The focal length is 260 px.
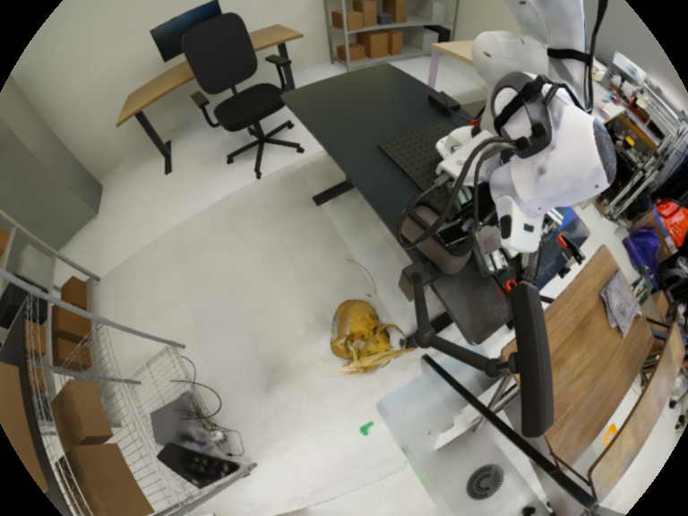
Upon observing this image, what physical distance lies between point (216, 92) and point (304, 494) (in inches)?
98.25

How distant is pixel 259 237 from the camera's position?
5.093 ft

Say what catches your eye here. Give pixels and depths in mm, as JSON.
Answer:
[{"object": "yellow bag", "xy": [352, 324], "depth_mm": 1171}, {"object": "grey towel", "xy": [615, 305], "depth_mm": 496}]

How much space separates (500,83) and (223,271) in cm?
157.0

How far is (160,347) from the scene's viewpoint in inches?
50.50

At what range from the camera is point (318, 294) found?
1371 mm

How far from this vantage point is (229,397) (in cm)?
115.3

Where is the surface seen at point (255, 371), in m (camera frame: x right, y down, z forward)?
(-0.452, 0.581, 1.211)

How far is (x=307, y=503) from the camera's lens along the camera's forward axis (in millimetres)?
887

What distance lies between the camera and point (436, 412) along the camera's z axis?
3.477 feet

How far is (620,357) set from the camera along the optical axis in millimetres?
445

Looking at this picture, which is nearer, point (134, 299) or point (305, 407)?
point (305, 407)

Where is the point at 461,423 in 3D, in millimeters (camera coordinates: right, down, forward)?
(575, 807, 1018)

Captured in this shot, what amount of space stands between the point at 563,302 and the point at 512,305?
52.9cm

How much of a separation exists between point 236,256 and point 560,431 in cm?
170.2

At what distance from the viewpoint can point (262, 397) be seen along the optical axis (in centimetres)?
115.1

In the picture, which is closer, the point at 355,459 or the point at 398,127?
the point at 398,127
